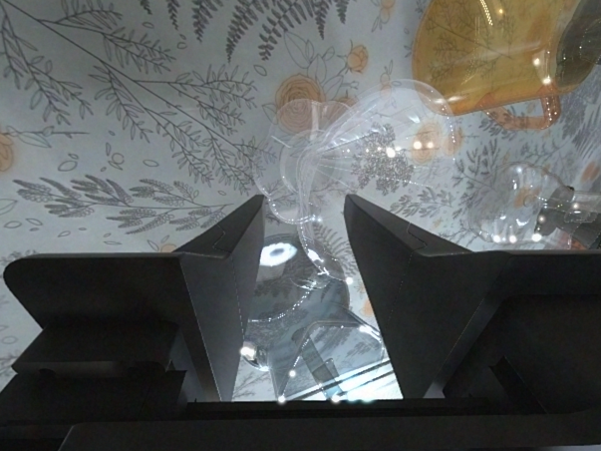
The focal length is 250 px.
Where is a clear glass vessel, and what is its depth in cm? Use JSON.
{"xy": [557, 214], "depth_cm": 25.6}
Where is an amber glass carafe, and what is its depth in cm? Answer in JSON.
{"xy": [478, 49], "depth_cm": 15.8}
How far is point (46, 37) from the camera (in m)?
0.114
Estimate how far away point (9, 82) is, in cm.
11.4
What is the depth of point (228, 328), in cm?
6.4
